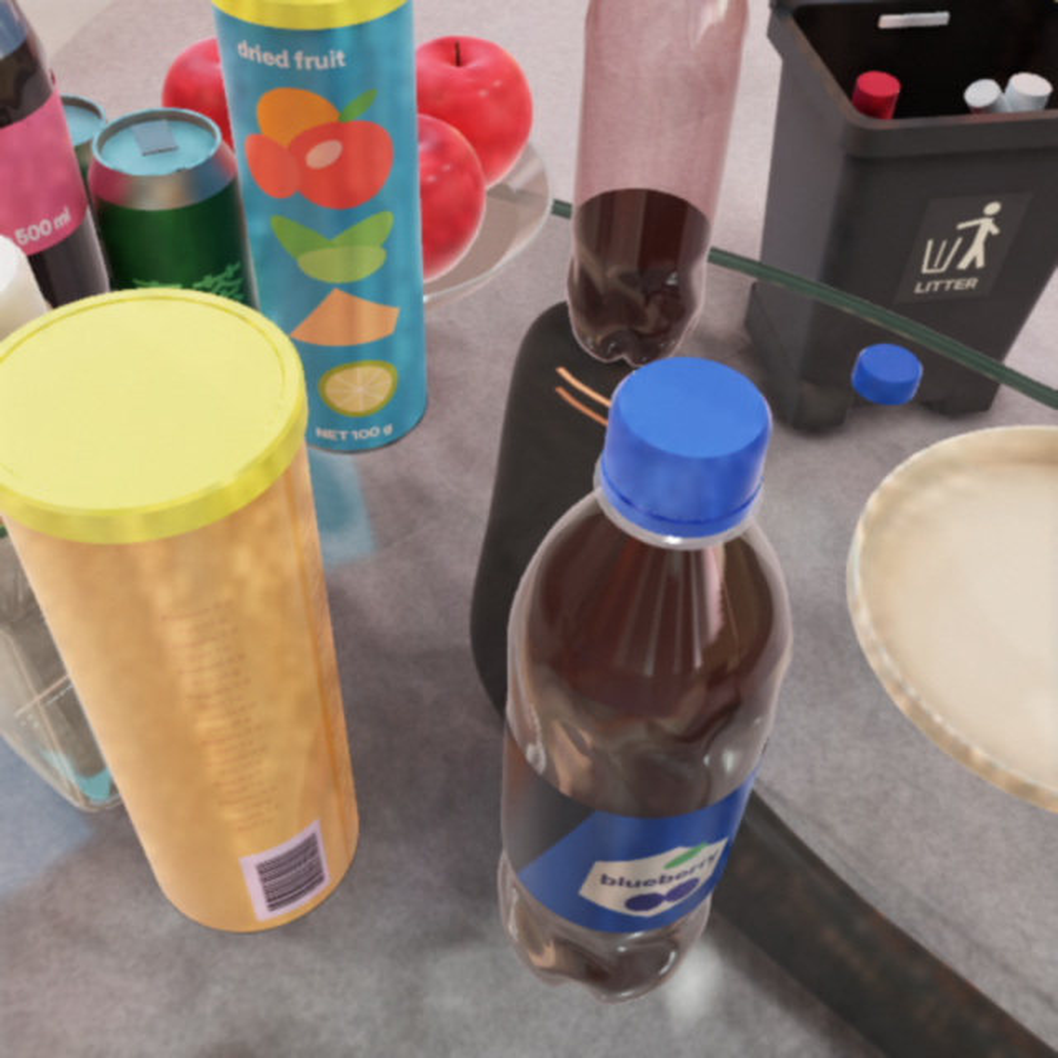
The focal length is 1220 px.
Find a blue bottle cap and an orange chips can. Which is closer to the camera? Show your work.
Blue bottle cap: pixel (890, 379), depth ≈ 55.3 cm
Orange chips can: pixel (202, 642), depth ≈ 27.1 cm
Depths: 27.1 < 55.3
Answer: orange chips can
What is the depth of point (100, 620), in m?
0.263
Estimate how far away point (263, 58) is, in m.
0.395
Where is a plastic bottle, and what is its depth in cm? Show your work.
Location: (638, 151)
Edges: (574, 174), (722, 185)
Apparent size = √((722 − 574)² + (185 − 174)²) = 148 px
Physical size ≈ 6.2 cm
Distance from the camera = focal length × physical size ÷ apparent size = 1220 × 6.2 ÷ 148 = 51.1 cm
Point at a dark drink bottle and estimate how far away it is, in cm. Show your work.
Location: (619, 668)
Edges: (507, 638), (775, 716)
Apparent size = √((775 − 507)² + (716 − 638)²) = 279 px
Physical size ≈ 6.0 cm
Distance from the camera = focal length × physical size ÷ apparent size = 1220 × 6.0 ÷ 279 = 26.2 cm
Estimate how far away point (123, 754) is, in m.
0.311
